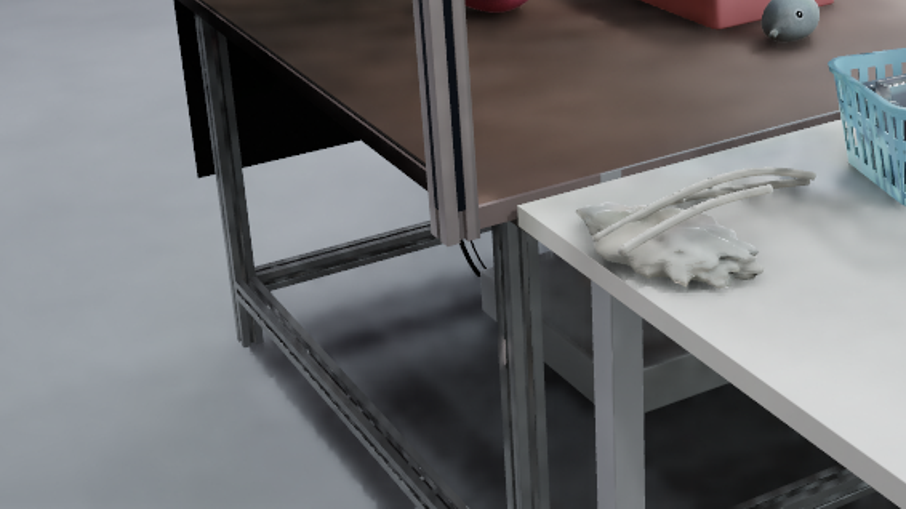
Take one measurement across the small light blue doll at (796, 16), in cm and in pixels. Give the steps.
True size: about 8.1 cm
Edge pixels: (762, 16), (819, 16)
Size in the image = 819 - 762 = 57 px
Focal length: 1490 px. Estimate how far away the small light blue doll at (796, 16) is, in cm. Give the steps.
Depth = focal length * true size / size in the image = 1490 * 8.1 / 57 = 211.7 cm
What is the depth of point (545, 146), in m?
1.730
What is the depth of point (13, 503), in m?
2.361
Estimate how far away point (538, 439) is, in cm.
177.8
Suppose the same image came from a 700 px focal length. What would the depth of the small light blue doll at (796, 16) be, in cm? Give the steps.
Depth = focal length * true size / size in the image = 700 * 8.1 / 57 = 99.5 cm
